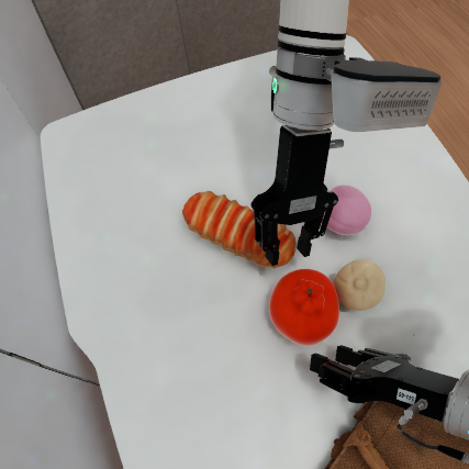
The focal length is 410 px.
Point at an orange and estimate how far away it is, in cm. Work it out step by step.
Location: (304, 317)
Edge pixels: (269, 307), (339, 307)
Size in pixels = 339 - 269 = 70 px
Actual size ≈ 7.5 cm
Distance = focal length · actual size / size in pixels = 410 · 7.5 / 70 = 43.9 cm
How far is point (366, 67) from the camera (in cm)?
25.7
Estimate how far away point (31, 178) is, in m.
0.56
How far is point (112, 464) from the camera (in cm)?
44.5
